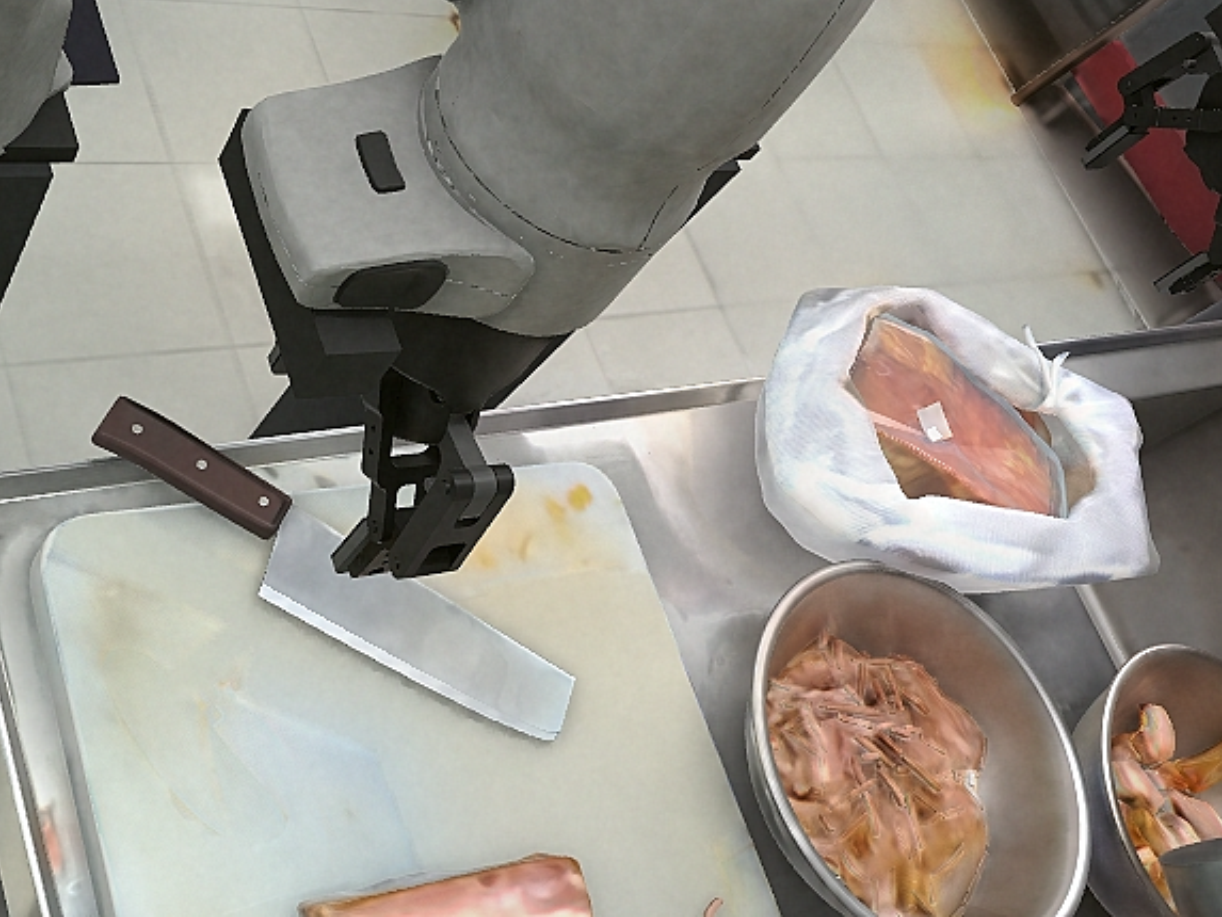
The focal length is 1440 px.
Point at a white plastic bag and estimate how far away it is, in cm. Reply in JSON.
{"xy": [815, 399], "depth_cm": 99.5}
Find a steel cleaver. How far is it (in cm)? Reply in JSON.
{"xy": [303, 566], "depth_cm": 82.3}
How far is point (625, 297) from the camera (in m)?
2.336
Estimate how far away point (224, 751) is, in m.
0.758
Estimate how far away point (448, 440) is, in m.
0.495
